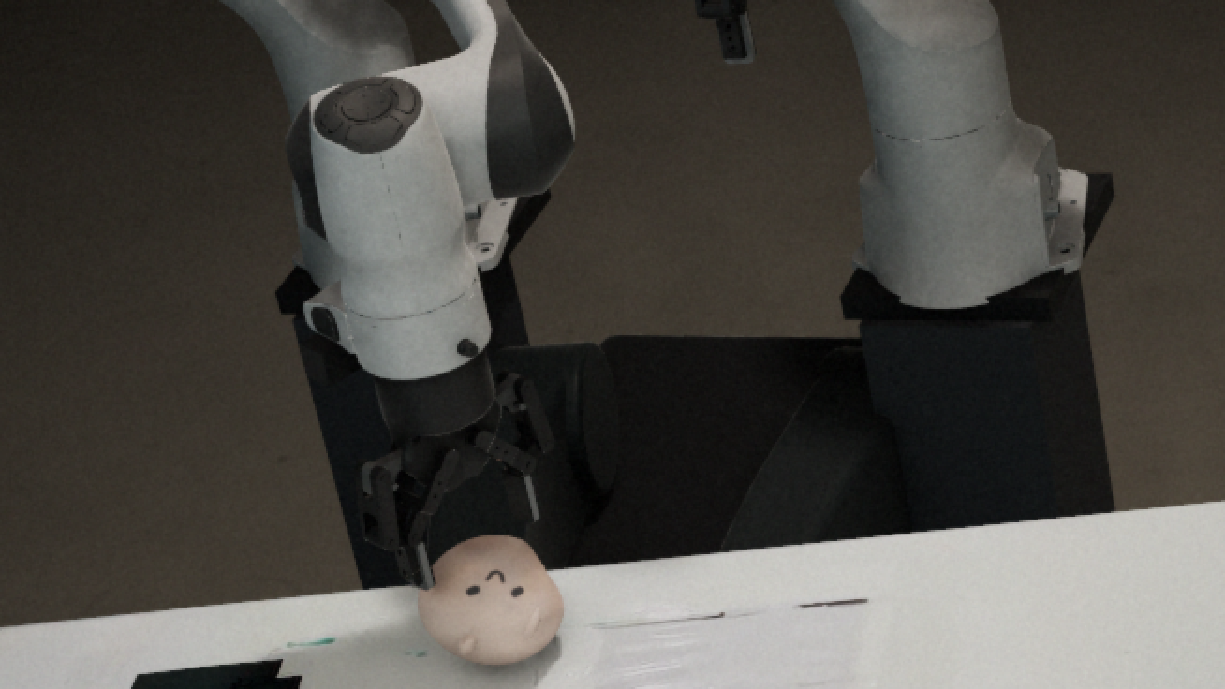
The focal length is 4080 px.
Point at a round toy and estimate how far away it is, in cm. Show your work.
Location: (471, 622)
Edge pixels: (452, 548), (525, 658)
Apparent size = sqrt((525 - 452)^2 + (658 - 548)^2) = 132 px
Physical size: about 8.9 cm
Depth = focal length * physical size / apparent size = 4080 * 8.9 / 132 = 275.1 cm
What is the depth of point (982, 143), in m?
3.13
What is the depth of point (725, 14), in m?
2.71
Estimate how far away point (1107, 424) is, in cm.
430.5
